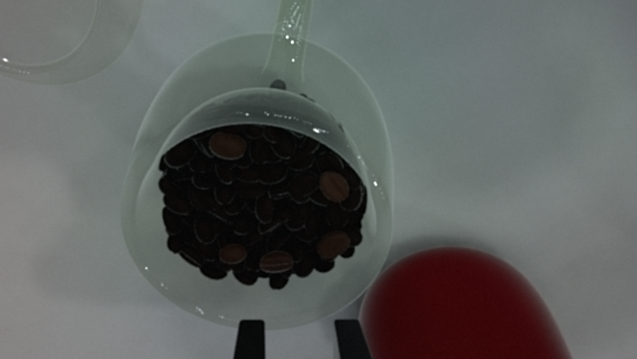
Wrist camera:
**Question:** Distance of the dark brown coffee beans at x=259, y=178 from the lens?
[a] 0.155 m
[b] 0.040 m
[c] 0.063 m
[d] 0.099 m
**Answer:** [a]

**Question:** Up or down from the gripper's aim in the wrist cam: how far to the bean at x=326, y=247? In m, please.
**Answer:** up: 0.017 m

**Question:** What is the glass at x=306, y=88's position relative to the fingertips, in the tool frame?
[a] right: 0.003 m / down: 0.071 m / forward: 0.020 m
[b] right: 0.003 m / up: 0.071 m / forward: 0.020 m
**Answer:** [b]

